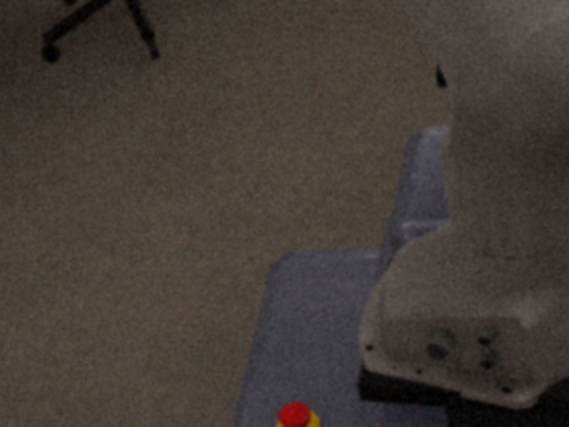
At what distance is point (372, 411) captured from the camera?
135.1cm

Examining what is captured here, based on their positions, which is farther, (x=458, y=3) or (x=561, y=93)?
(x=458, y=3)

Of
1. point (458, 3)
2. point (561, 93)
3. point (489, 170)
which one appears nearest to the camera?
point (561, 93)

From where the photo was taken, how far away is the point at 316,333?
1.487 meters

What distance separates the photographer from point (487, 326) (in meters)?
0.875

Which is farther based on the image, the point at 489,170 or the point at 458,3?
the point at 489,170

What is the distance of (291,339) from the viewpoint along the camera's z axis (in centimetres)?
148.8

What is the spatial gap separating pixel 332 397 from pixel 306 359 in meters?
0.082

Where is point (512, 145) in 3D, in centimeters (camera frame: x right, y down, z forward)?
(15.3, -4.5, 71.8)

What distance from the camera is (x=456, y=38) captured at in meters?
0.690

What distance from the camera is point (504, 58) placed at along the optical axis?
0.649 metres

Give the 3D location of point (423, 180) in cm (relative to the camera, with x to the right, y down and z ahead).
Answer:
(15.4, -3.6, 116.9)

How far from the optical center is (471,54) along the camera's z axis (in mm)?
675

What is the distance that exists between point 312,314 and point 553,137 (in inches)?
34.43

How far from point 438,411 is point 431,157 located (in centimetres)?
31.9

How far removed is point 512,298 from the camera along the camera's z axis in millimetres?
858

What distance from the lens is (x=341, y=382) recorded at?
1407mm

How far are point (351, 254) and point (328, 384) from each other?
260mm

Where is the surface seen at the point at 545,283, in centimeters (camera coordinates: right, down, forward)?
(20.9, 5.8, 84.9)

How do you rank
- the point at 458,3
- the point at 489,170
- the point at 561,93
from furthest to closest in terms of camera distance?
1. the point at 489,170
2. the point at 458,3
3. the point at 561,93

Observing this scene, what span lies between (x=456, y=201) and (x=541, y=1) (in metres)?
0.216

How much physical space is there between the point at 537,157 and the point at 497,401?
25.3 centimetres
